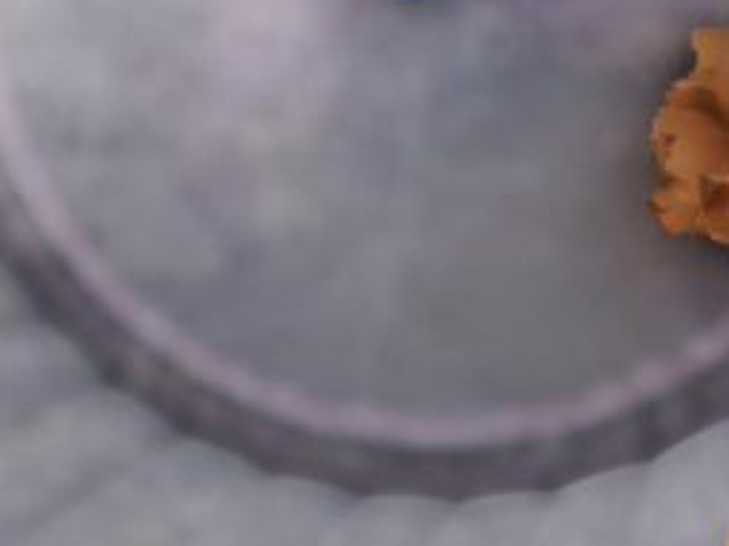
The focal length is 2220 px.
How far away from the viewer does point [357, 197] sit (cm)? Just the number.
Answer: 40
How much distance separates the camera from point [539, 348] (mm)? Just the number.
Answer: 394
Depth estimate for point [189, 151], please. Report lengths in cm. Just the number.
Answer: 40
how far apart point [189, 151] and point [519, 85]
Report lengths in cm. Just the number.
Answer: 6
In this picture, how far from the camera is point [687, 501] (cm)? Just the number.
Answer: 34
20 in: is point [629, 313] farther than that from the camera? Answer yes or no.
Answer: no
